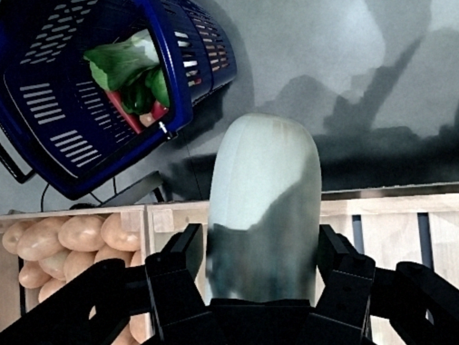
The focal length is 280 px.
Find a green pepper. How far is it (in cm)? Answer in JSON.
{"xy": [137, 103], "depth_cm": 73.0}
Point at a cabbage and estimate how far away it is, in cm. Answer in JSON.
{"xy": [276, 203], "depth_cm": 11.0}
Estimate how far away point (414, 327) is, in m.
0.10
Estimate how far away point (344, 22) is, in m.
0.60
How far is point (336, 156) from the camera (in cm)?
73.7
